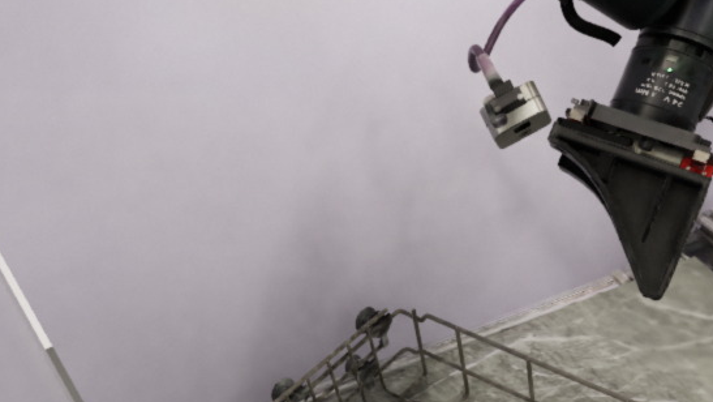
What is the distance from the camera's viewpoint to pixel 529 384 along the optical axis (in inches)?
33.60

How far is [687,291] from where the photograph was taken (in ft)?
3.312

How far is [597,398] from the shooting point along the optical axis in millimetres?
907

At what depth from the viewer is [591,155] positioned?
2.020 feet

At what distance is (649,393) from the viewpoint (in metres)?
0.898

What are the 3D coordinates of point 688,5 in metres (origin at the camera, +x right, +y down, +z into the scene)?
(0.209, -0.121, 0.613)

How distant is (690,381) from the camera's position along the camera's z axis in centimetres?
90.0

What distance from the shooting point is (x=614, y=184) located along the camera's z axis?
0.609m

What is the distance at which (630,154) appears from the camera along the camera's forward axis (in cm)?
59.0

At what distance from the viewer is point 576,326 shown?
39.41 inches
